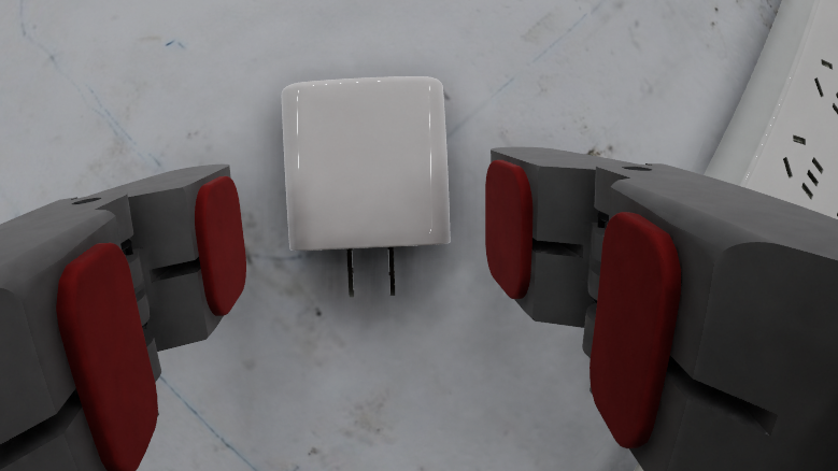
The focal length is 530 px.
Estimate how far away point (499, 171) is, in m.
0.12
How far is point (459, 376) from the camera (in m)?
0.18
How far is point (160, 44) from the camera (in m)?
0.17
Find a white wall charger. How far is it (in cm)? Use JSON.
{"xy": [381, 150], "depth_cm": 14.4}
